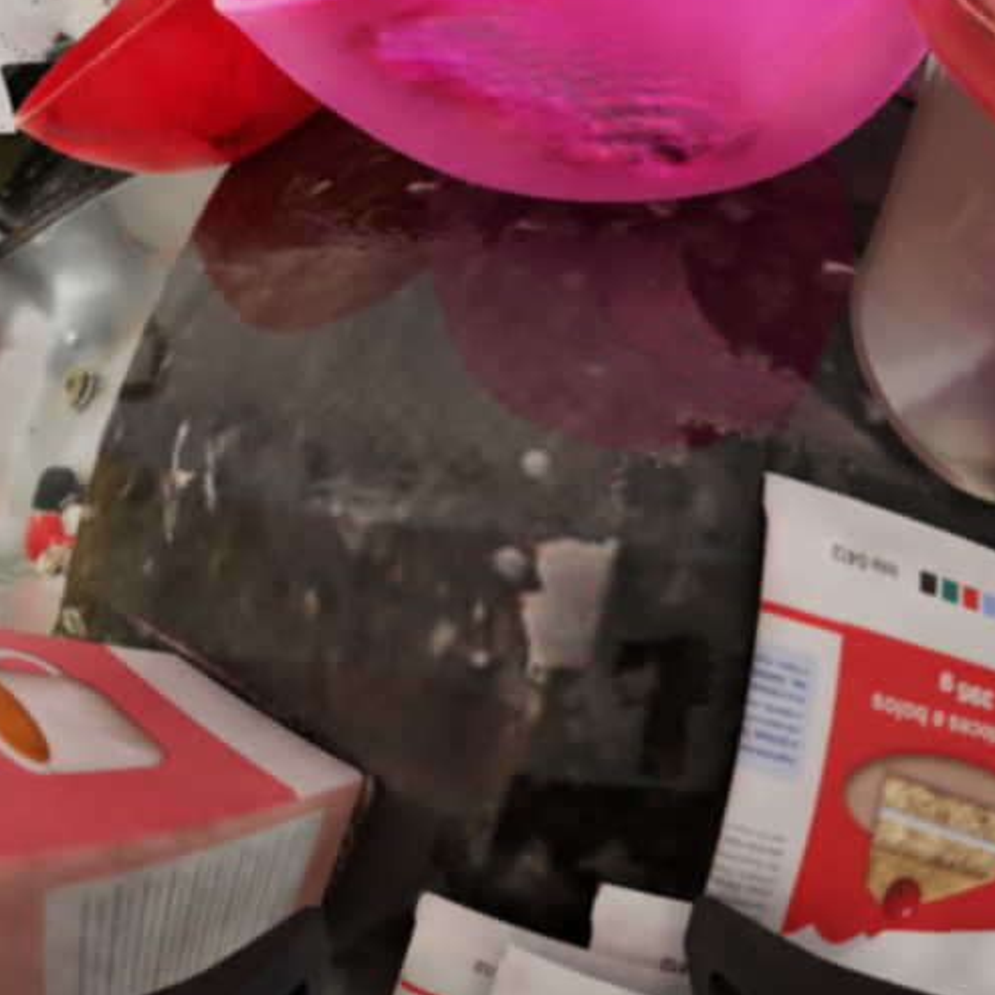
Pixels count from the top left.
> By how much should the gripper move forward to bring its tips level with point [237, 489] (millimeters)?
Approximately 79mm.
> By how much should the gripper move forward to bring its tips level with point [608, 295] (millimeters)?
Approximately 66mm.
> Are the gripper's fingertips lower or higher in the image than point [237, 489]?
Lower.
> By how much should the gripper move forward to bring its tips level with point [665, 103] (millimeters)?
Approximately 8mm.
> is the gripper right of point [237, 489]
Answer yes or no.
Yes.
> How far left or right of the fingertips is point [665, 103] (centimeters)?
Right 2.8cm.
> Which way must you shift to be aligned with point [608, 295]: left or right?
Right.
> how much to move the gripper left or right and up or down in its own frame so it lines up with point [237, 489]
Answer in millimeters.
Left 79mm; up 79mm.
